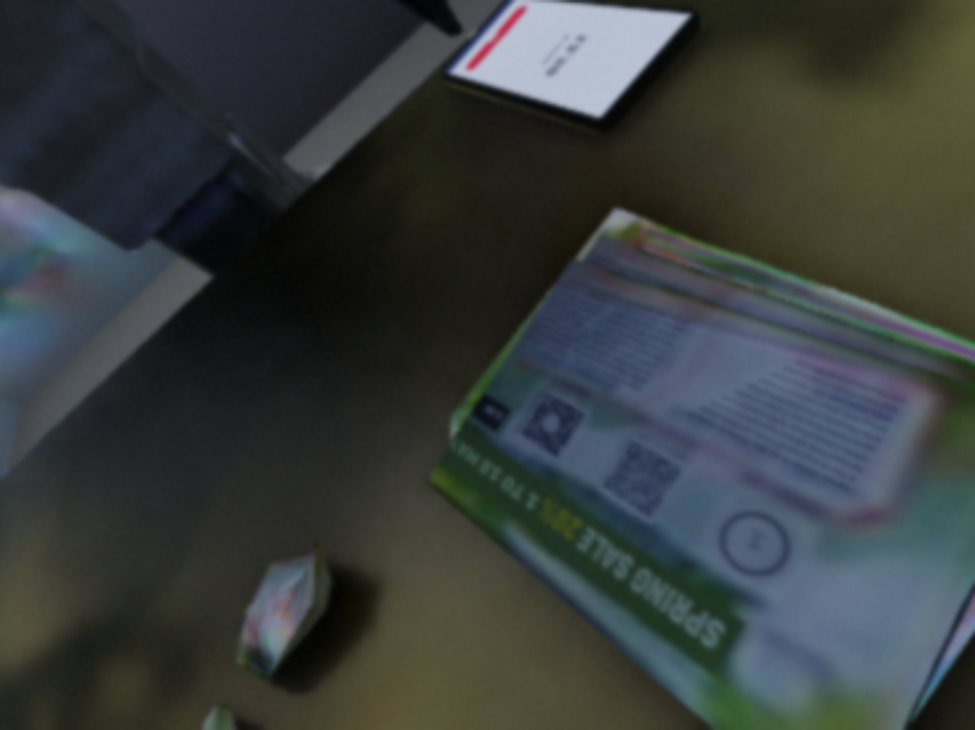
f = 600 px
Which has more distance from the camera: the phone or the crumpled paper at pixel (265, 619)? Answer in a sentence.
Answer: The phone lies farther out.
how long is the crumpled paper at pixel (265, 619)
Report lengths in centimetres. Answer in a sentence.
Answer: It comes to about 5.6 centimetres.
